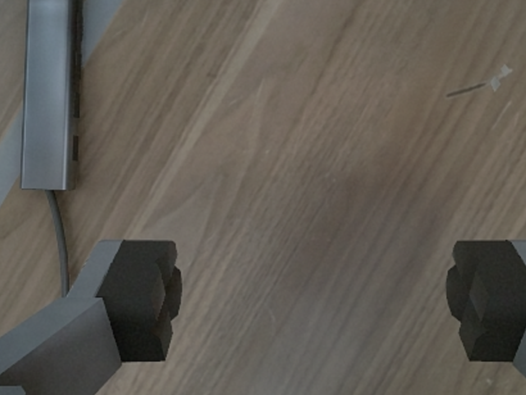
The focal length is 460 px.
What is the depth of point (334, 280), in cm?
24.6
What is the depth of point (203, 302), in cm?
24.7
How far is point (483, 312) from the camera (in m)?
0.08
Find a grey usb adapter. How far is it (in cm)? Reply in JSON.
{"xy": [53, 68], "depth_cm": 24.0}
